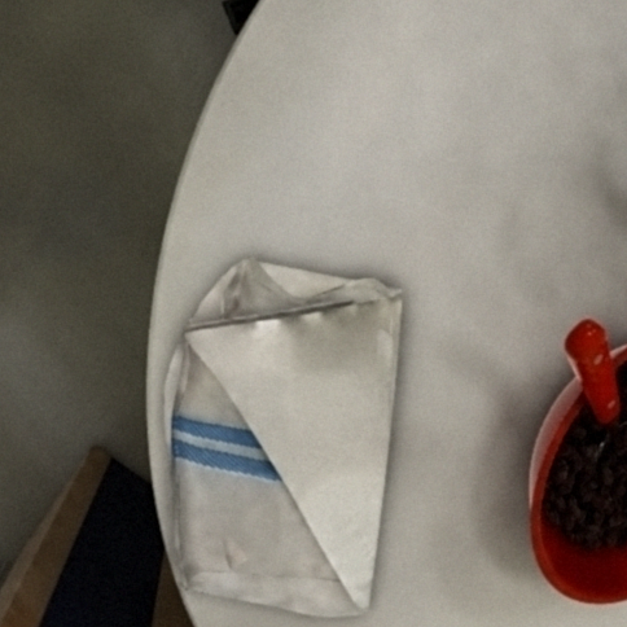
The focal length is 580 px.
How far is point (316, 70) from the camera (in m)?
0.257
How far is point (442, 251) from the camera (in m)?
0.280
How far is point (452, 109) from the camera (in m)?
0.266
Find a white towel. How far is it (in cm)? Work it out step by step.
Location: (310, 518)
Endpoints: (164, 423), (388, 449)
Span in pixels = √((388 − 164)² + (449 − 423)²) = 226 px
Physical span ≈ 11.3 cm
Distance from the camera = focal length × physical span ÷ span in pixels = 580 × 11.3 ÷ 226 = 29.0 cm
